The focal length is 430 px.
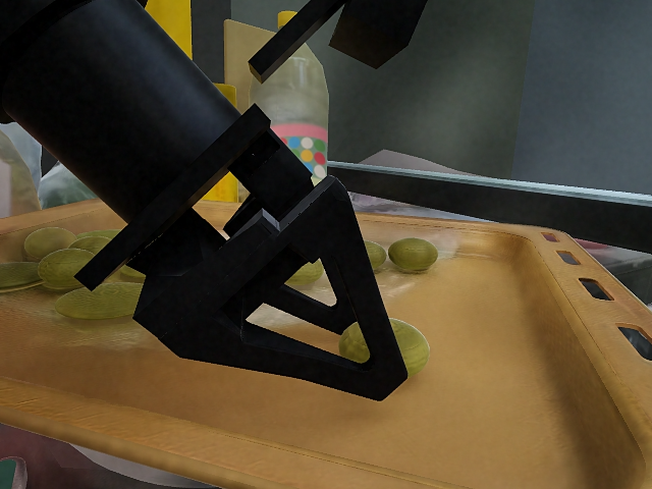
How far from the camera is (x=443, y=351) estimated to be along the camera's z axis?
0.20m

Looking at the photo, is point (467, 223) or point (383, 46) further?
point (467, 223)

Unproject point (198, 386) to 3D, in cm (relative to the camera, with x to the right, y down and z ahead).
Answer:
(-5.1, 5.7, 17.1)

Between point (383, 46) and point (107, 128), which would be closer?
point (107, 128)

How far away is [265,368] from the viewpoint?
13.3 cm

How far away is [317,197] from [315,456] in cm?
6.5

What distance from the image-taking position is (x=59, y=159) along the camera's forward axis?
5.45 inches

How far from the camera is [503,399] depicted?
16.7cm

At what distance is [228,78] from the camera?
90.4 centimetres

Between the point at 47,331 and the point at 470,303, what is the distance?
235mm

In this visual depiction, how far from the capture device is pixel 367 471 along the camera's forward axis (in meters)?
0.10

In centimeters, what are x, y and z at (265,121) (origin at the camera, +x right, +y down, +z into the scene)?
(-1.5, -3.1, 10.9)

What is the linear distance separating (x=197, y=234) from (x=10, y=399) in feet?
0.24

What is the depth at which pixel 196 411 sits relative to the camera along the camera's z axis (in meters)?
0.15

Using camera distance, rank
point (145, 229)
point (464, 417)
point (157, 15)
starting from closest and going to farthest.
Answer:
point (145, 229) < point (464, 417) < point (157, 15)

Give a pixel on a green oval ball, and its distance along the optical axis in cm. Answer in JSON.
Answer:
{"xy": [422, 259], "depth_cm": 31.7}

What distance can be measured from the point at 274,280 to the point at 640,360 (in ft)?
0.45

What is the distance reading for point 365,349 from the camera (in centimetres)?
17.0
